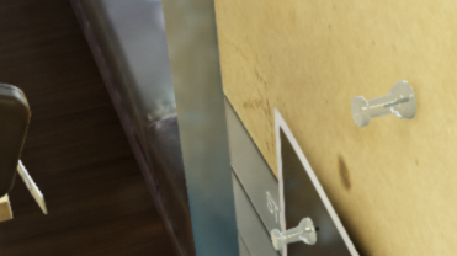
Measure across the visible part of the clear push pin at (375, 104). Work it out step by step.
Actual size: about 1.5 cm
Endpoints: (351, 108), (414, 98)
Size in pixels = sqrt((414 - 351)^2 + (108 - 98)^2) = 64 px
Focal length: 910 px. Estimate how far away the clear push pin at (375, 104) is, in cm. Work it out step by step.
Depth = focal length * actual size / size in pixels = 910 * 1.5 / 64 = 21.3 cm
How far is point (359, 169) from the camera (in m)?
0.257
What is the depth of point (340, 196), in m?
0.279
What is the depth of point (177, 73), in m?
0.548
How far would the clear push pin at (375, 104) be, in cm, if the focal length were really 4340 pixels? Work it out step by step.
Depth = focal length * actual size / size in pixels = 4340 * 1.5 / 64 = 101.7 cm
